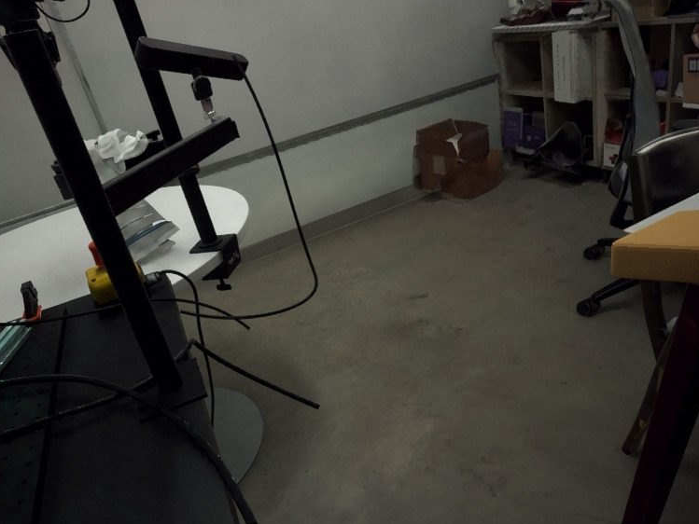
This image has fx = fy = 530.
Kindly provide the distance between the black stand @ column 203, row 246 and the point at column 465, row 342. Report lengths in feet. about 3.4 feet
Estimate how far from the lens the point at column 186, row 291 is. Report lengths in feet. about 8.7 feet
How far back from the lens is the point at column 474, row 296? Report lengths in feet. about 6.8 feet
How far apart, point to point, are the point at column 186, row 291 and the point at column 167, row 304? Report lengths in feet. about 6.4 feet
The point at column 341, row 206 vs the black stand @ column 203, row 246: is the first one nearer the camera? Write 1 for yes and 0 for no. 0
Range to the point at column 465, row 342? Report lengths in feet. about 6.0 feet
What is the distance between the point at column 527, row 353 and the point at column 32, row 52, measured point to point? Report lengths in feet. about 5.3 feet
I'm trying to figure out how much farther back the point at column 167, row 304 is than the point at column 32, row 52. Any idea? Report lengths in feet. about 1.2 feet
